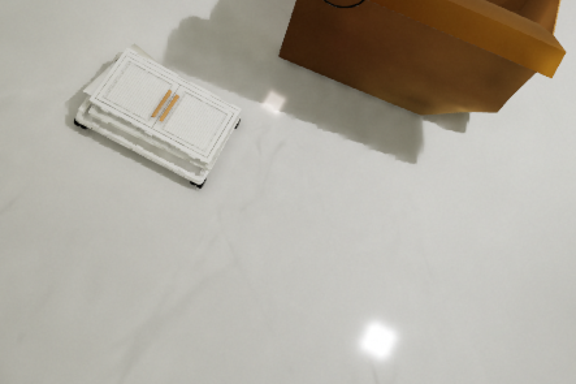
What is the real-world size of the white door panel @ (146, 95) at its longest? I need it in meters. Digits only.
Answer: 0.36
Give me the range from the camera to the white door panel @ (146, 95). I need it in meters. Digits only.
Answer: 1.96
